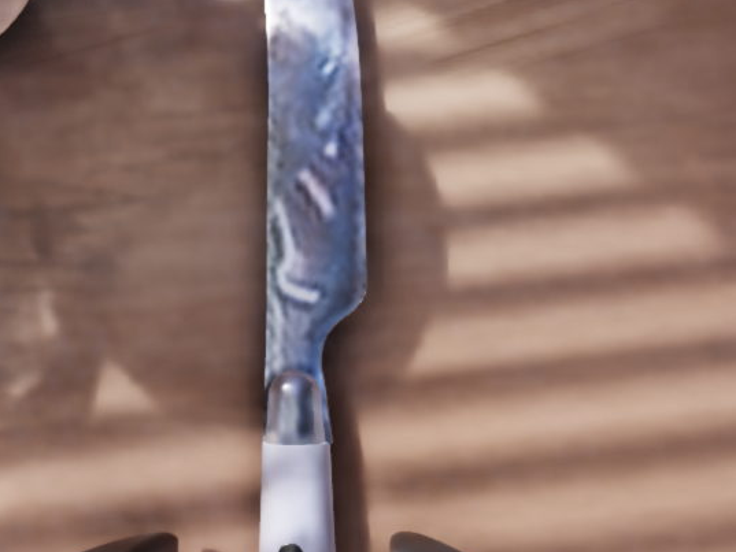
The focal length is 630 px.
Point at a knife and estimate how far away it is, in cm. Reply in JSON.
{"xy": [293, 548], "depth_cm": 11.9}
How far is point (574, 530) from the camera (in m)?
0.13
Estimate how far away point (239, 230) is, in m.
0.14
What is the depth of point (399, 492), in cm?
13.1
